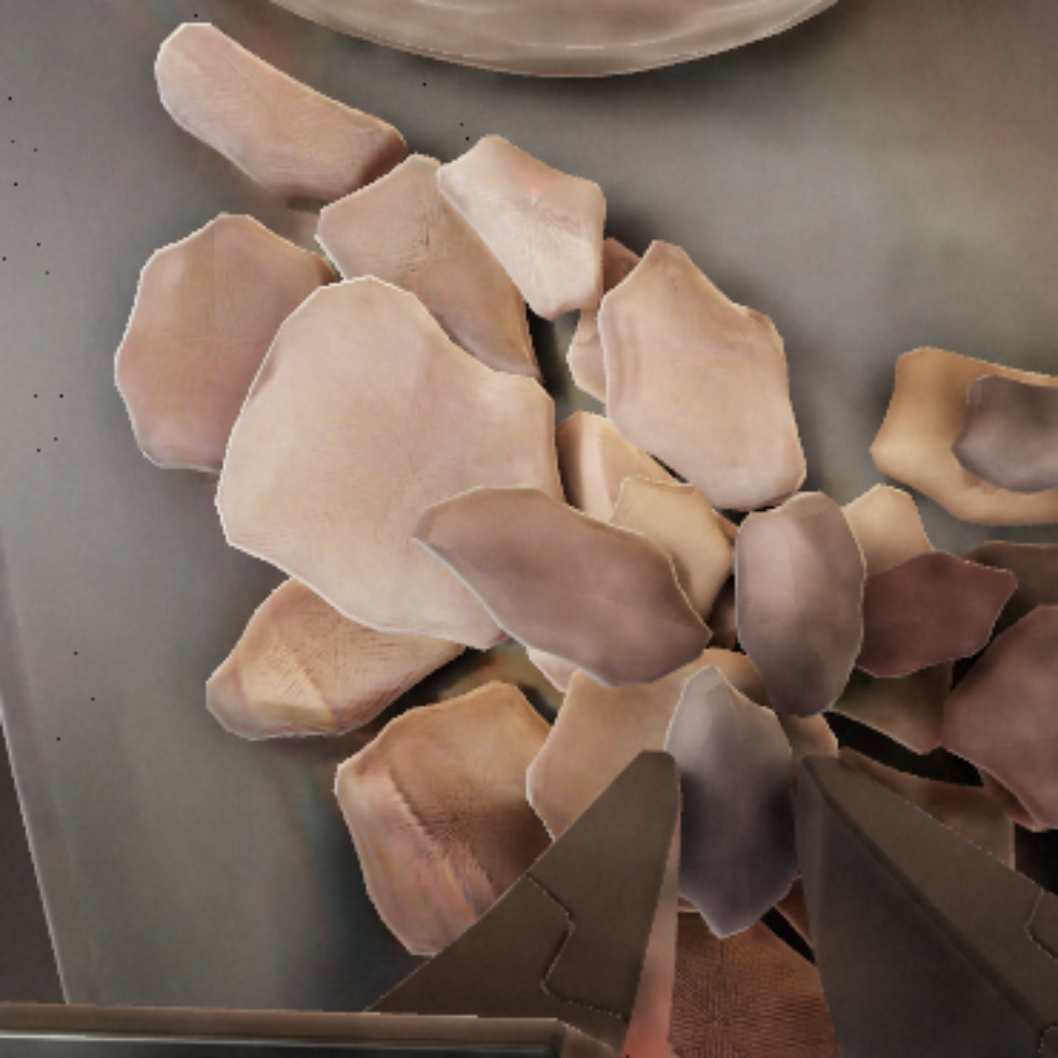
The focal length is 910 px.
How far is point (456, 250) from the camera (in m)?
0.135
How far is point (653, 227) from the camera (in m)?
0.156
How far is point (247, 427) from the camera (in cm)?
12.0
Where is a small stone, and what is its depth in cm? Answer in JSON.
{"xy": [730, 810], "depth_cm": 9.9}
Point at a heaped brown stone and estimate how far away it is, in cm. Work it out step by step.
Pixel: (733, 444)
Edges: (603, 297), (798, 480)
Size in the image = sqrt((798 - 603)^2 + (480 - 297)^2) = 267 px
True size ≈ 3.7 cm
Depth = focal length * true size / size in the image = 910 * 3.7 / 267 = 12.6 cm
